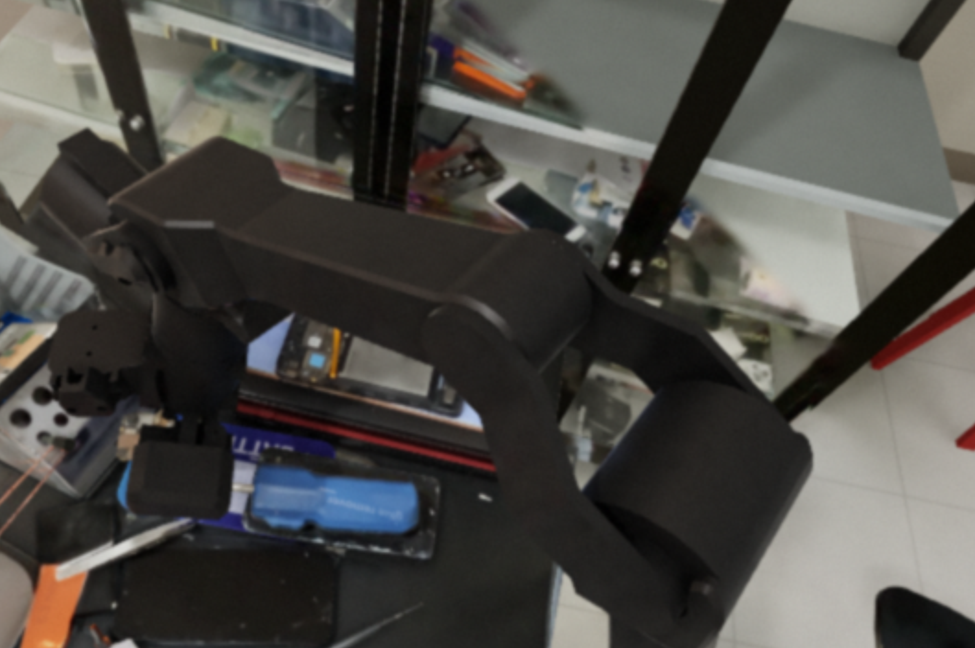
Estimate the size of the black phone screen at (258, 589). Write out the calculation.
Actual span ~ 16.7 cm
Edges: (123, 585), (333, 592)
Apparent span = sqrt((333 - 123)**2 + (592 - 585)**2) = 210 px
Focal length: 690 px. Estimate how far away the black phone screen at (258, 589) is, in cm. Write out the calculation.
Distance from the camera = focal length * actual span / apparent span = 690 * 16.7 / 210 = 54.9 cm
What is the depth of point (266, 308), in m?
0.366
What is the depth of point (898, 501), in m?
1.513
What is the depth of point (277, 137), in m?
1.121
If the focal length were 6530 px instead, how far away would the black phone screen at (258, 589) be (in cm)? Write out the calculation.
Distance from the camera = focal length * actual span / apparent span = 6530 * 16.7 / 210 = 519.3 cm
